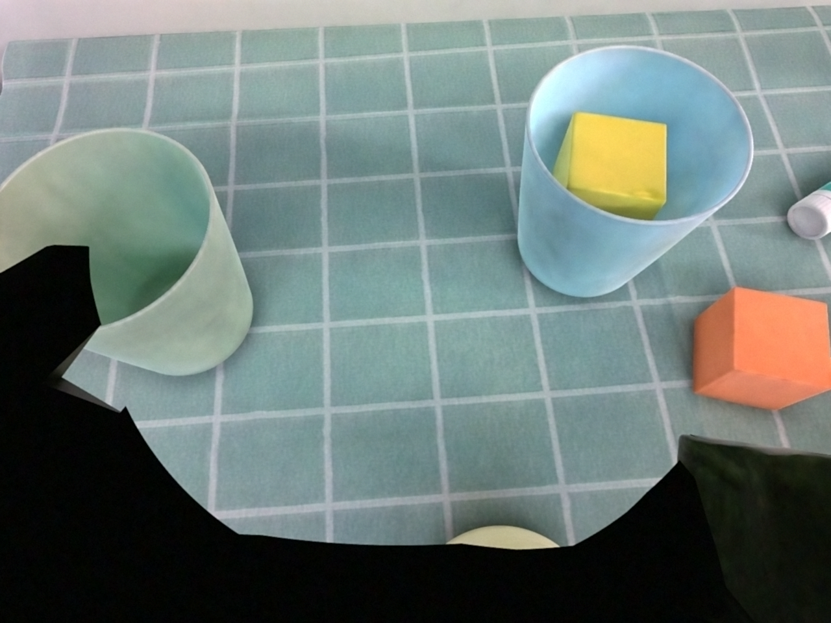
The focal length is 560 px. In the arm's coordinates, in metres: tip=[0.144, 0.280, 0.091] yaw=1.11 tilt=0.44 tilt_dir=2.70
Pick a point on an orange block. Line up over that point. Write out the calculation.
Orange block: at (760, 328)
Going straight down, the gripper lands at: (413, 516)
Gap right in the image ≈ 0.133 m
Gap up in the image ≈ 0.065 m
Image right, in the arm's axes = (cos(yaw), sin(yaw)) = (cos(1.11), sin(1.11)) = (0.445, 0.896)
Image up, in the arm's axes = (-sin(yaw), cos(yaw)) = (-0.896, 0.445)
Move = gap right × image right + gap up × image up = 0.133 × (0.445, 0.896) + 0.065 × (-0.896, 0.445) = (0.001, 0.148) m
Target = tip + move = (0.144, 0.280) + (0.001, 0.148) = (0.145, 0.428) m
Distance to move = √(0.001² + 0.148²) = 0.148 m
Lined up before moving (within 0.02 m)? 0.148 ≥ 0.02, so no
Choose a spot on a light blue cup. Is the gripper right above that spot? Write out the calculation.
Light blue cup: at (717, 139)
Going straight down, the gripper lands at: (413, 516)
Gap right in the image ≈ 0.112 m
Gap up in the image ≈ 0.126 m
Image right, in the arm's axes = (cos(yaw), sin(yaw)) = (cos(1.11), sin(1.11)) = (0.445, 0.896)
Image up, in the arm's axes = (-sin(yaw), cos(yaw)) = (-0.896, 0.445)
Move = gap right × image right + gap up × image up = 0.112 × (0.445, 0.896) + 0.126 × (-0.896, 0.445) = (-0.063, 0.156) m
Target = tip + move = (0.144, 0.280) + (-0.063, 0.156) = (0.081, 0.436) m
Distance to move = √((-0.063)² + 0.156²) = 0.168 m
Lined up (within 0.02 m)? 0.168 ≥ 0.02, so no
